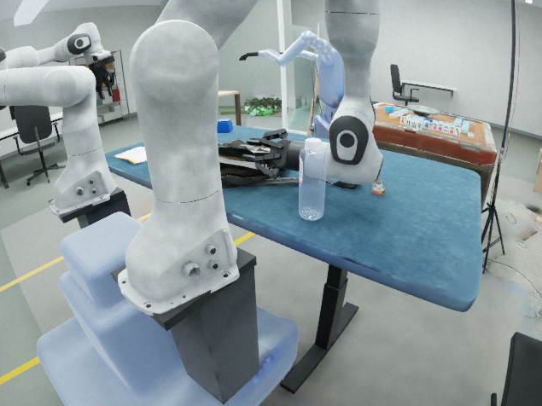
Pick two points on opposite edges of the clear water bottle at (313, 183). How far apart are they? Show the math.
Real size ≈ 5.5 cm
Opposite edges: (298, 183), (325, 184)
Apparent size = √((325 - 298)² + (184 - 183)²) = 27 px
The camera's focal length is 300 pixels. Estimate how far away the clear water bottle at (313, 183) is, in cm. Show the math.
Depth = focal length × real size / apparent size = 300 × 5.5 / 27 = 61.1 cm
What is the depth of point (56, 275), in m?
1.69
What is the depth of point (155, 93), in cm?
29.5
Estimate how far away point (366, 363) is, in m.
1.06
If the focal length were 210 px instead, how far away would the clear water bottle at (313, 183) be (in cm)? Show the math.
Depth = focal length × real size / apparent size = 210 × 5.5 / 27 = 42.8 cm
